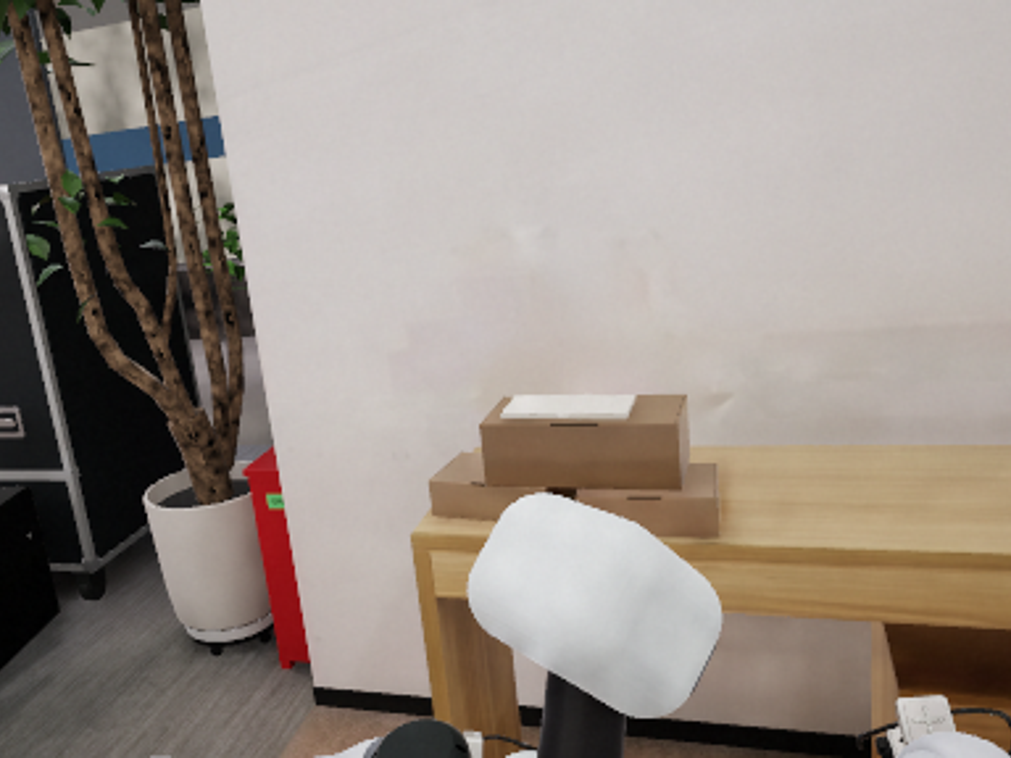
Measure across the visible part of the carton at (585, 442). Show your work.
Physical span ~ 29.3 cm
Endpoints: (482, 442), (689, 442)
Span in pixels = 689 - 482 = 207 px
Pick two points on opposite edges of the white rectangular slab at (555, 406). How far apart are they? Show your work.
Physical span ~ 18.4 cm
Endpoints: (506, 406), (631, 406)
Span in pixels = 631 - 506 = 125 px
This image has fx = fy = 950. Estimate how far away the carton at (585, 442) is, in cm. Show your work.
Depth = focal length * physical span / span in pixels = 950 * 29.3 / 207 = 134.5 cm
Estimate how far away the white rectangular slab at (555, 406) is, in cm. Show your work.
Depth = focal length * physical span / span in pixels = 950 * 18.4 / 125 = 139.8 cm
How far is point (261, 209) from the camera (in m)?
2.09
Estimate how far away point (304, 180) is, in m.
2.04
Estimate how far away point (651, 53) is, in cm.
174.1
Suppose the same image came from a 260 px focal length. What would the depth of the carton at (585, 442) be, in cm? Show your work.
Depth = focal length * physical span / span in pixels = 260 * 29.3 / 207 = 36.8 cm
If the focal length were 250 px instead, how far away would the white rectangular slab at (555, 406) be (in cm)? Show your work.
Depth = focal length * physical span / span in pixels = 250 * 18.4 / 125 = 36.8 cm
